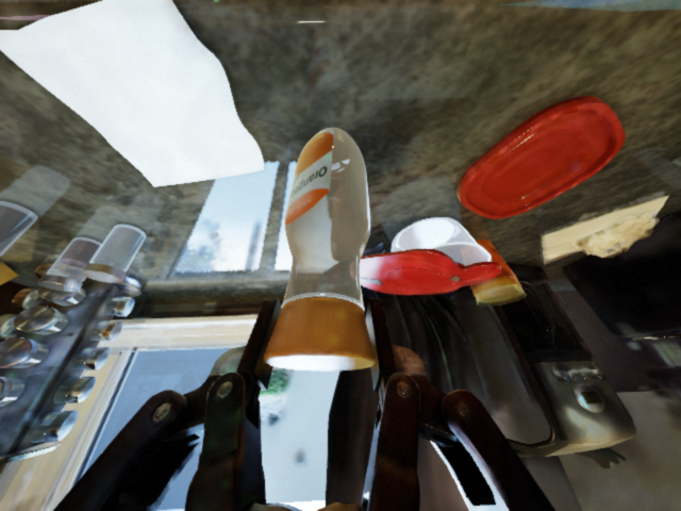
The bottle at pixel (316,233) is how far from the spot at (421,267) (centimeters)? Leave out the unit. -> 23.2
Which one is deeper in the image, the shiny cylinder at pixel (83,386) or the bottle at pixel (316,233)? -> shiny cylinder
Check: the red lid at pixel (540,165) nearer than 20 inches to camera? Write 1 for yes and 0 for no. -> 1
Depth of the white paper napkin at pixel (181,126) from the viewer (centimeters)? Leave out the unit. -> 21.3
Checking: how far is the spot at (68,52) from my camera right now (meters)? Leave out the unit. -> 0.164
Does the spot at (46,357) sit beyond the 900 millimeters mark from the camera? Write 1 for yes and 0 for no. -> 0
